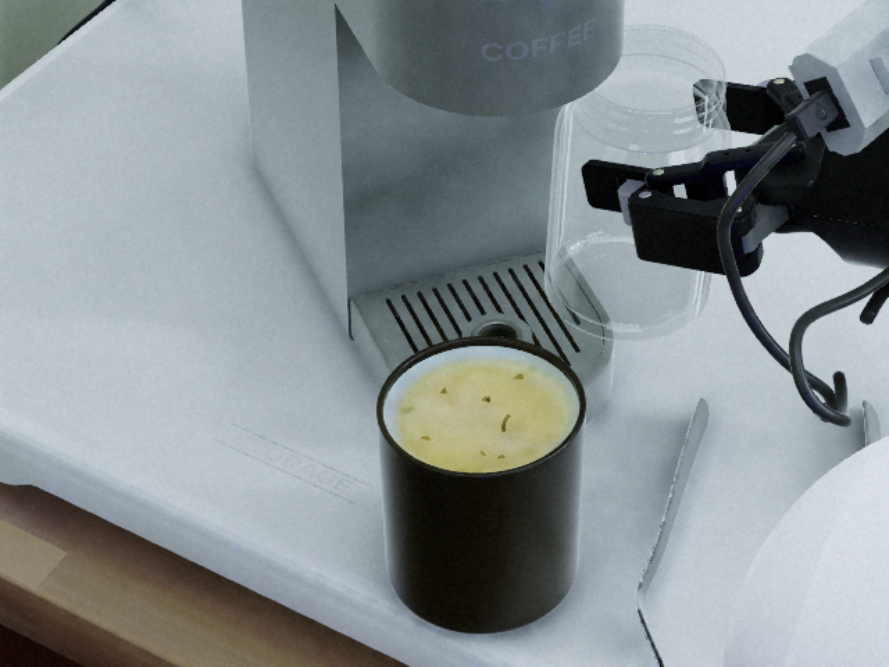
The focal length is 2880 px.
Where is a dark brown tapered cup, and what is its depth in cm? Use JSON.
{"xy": [502, 425], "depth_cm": 119.8}
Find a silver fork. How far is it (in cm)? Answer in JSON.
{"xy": [668, 517], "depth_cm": 127.3}
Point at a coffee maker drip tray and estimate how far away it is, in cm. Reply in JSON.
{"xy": [384, 364], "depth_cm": 133.5}
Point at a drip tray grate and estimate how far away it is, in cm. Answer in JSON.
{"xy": [522, 266], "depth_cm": 138.4}
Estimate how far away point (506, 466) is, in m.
1.183
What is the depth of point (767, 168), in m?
1.085
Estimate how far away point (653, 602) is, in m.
1.252
